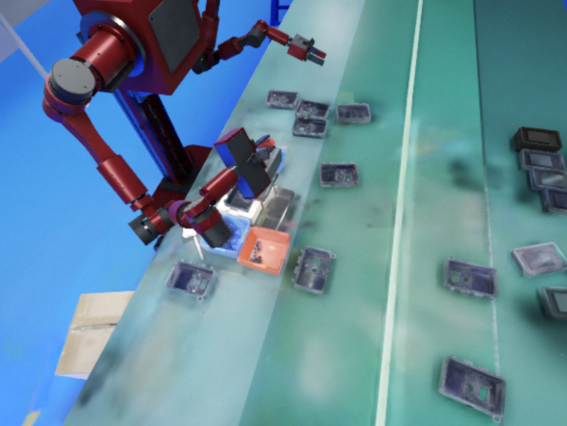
Who's closer to the camera, the red bin at (277, 241) or the dark grey housing at (327, 169)?
Answer: The closer one is the red bin.
The surface at (86, 85) is how far from the camera? No need to be exact.
Answer: Maybe 72 centimetres.
Is the camera closer to the surface at (77, 91) than to the surface at (63, 362)? (yes/no)
Answer: Yes.
I need to know: is the surface at (67, 64) nearer the camera than the surface at (114, 305) is? (yes/no)
Answer: Yes.
Checking: how far is the surface at (233, 220) from my camera right now? No need to be exact.
Answer: 104 centimetres, roughly.
